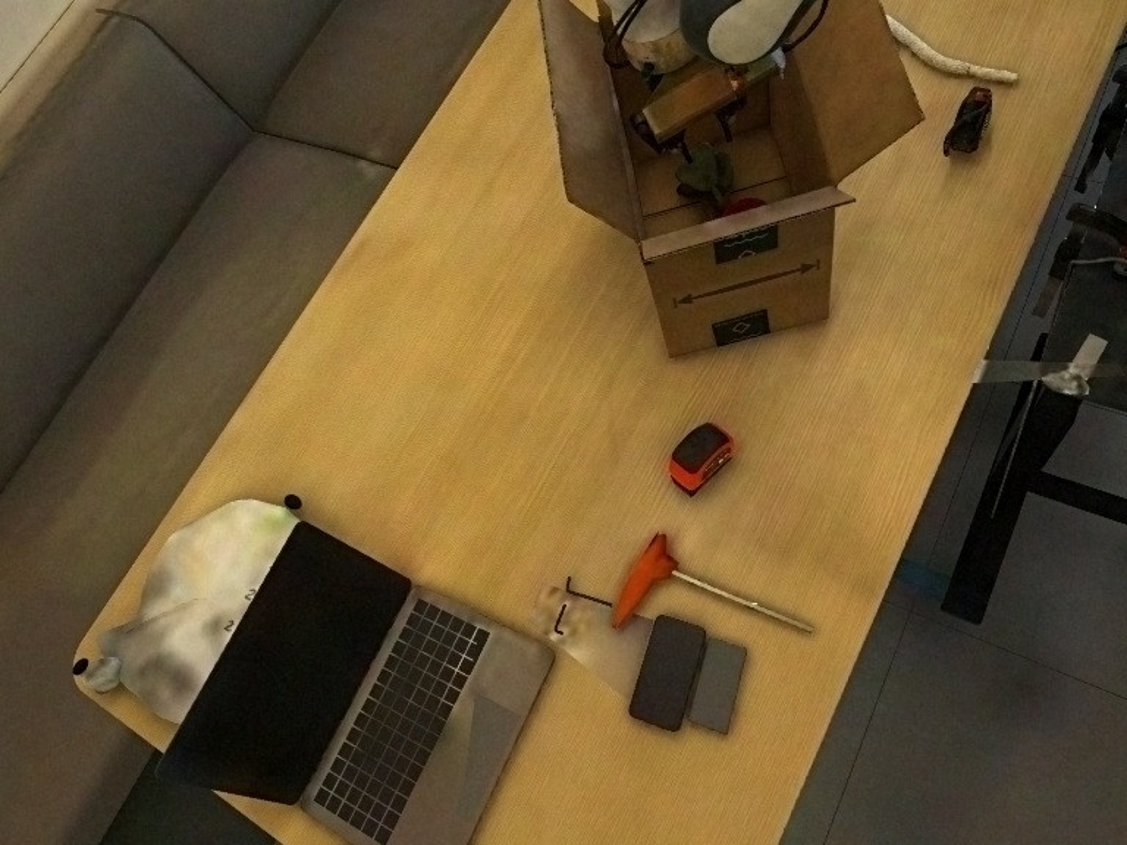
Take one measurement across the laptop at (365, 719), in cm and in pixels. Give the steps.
Actual size: about 33.1 cm
Edges: (226, 647), (495, 786)
Size in the image = sqrt((495 - 226)^2 + (786 - 647)^2) = 303 px
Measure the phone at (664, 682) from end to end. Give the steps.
Actual size: about 11.7 cm
Edges: (652, 724), (683, 621)
Size in the image = sqrt((683 - 652)^2 + (724 - 621)^2) = 108 px
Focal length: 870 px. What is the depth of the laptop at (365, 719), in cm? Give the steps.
Depth = focal length * actual size / size in the image = 870 * 33.1 / 303 = 95.0 cm
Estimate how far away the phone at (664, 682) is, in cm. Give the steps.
Depth = focal length * actual size / size in the image = 870 * 11.7 / 108 = 94.2 cm
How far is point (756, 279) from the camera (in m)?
0.997
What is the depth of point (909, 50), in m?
1.242
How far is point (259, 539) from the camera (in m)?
1.128
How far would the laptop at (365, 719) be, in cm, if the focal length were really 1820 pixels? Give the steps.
Depth = focal length * actual size / size in the image = 1820 * 33.1 / 303 = 198.8 cm
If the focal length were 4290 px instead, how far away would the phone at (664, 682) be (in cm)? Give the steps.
Depth = focal length * actual size / size in the image = 4290 * 11.7 / 108 = 464.8 cm
